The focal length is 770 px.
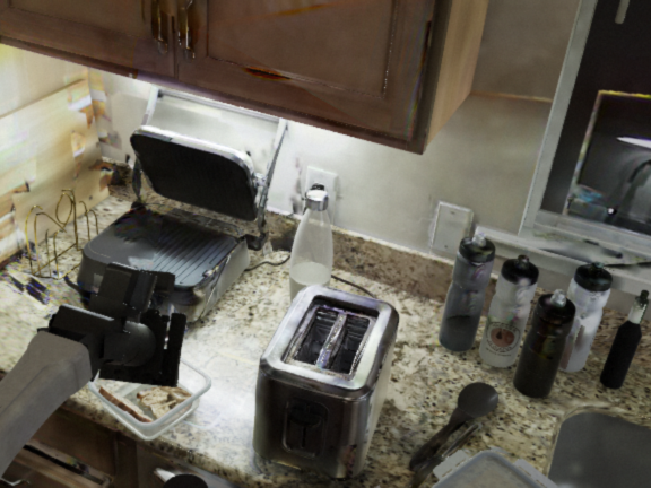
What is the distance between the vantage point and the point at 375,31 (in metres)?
1.166

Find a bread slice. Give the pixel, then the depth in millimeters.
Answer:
(128, 407), 1262 millimeters

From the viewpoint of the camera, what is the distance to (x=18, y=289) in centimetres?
160.3

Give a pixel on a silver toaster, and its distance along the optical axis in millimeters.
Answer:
(329, 417), 1179 millimeters

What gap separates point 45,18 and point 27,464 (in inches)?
33.58

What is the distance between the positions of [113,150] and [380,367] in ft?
3.377

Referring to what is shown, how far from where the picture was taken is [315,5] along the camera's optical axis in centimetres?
118.3

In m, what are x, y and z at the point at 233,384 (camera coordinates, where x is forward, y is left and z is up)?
(1.426, 0.170, -0.260)

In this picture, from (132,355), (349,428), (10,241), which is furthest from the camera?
(10,241)

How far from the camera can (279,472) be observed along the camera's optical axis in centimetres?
126.3

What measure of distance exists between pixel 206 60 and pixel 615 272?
34.06 inches

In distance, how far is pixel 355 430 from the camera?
119.3cm

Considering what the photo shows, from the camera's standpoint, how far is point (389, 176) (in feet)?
5.376

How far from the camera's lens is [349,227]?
1740 mm

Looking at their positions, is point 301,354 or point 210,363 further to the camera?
point 210,363

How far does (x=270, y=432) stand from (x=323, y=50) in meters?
0.608

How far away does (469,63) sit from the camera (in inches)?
54.86

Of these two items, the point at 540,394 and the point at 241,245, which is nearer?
the point at 540,394

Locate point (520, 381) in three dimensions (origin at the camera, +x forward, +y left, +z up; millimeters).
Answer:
(1464, -363, -256)
